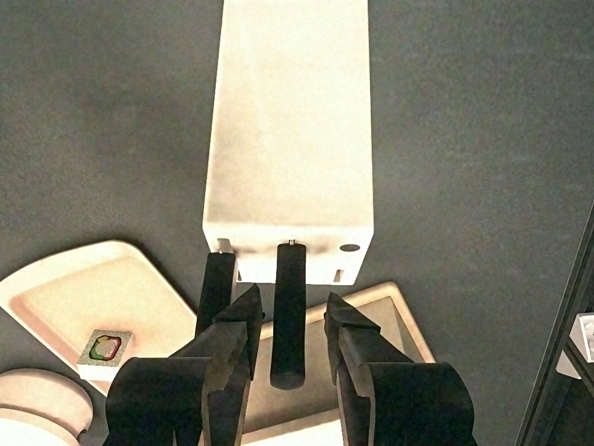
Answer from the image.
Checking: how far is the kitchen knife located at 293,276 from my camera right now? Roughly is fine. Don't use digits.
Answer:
Six inches.
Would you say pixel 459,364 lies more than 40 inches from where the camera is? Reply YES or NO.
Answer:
NO.
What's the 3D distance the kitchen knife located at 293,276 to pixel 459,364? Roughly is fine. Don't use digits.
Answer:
Thirteen inches.
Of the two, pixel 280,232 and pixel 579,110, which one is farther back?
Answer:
Pixel 579,110.
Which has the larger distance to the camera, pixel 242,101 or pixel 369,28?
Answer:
Pixel 369,28.
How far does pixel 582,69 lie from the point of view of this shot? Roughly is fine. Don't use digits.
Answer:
Ten inches.
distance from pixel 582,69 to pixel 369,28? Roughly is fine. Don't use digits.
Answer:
Five inches.
